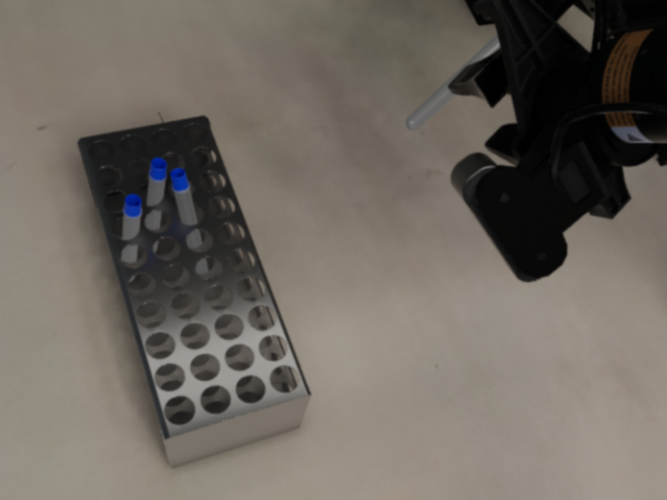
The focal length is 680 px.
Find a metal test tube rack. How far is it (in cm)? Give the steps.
Position in the image: (220, 410)
Endpoints: (144, 126), (246, 445)
Apparent size = √((246 - 144)² + (445 - 126)²) = 335 px
True size ≈ 28.0 cm
Depth = focal length × true size / apparent size = 680 × 28.0 / 335 = 56.8 cm
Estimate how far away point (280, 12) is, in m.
0.77
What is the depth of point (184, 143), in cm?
57.4
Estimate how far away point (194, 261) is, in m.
0.53
